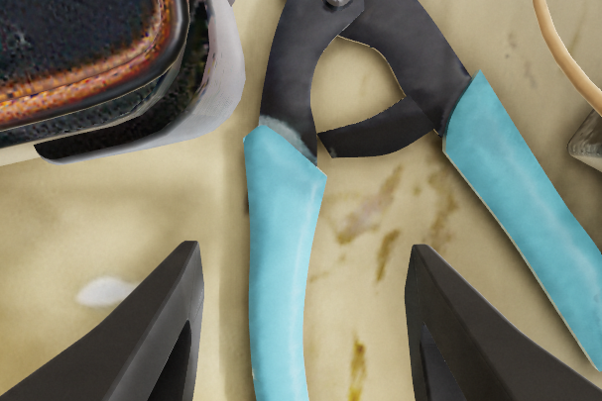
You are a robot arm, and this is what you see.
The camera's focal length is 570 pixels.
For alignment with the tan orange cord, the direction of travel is right.
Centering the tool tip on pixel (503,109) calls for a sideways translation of 5cm to the right.
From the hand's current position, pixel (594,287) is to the right.
